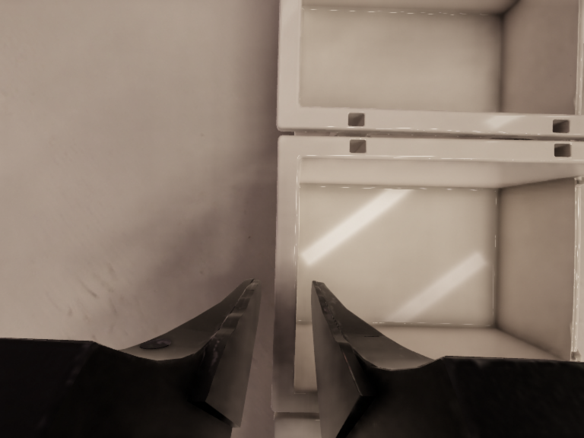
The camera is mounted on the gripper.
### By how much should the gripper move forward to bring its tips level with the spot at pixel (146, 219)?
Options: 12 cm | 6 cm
6 cm

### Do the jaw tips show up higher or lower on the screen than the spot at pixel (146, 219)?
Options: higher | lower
lower

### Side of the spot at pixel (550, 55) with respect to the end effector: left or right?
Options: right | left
right

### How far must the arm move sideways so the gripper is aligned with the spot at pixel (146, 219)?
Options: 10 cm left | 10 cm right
10 cm left

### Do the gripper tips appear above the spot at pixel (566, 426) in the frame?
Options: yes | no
yes

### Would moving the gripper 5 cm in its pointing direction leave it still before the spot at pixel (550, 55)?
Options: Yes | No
Yes

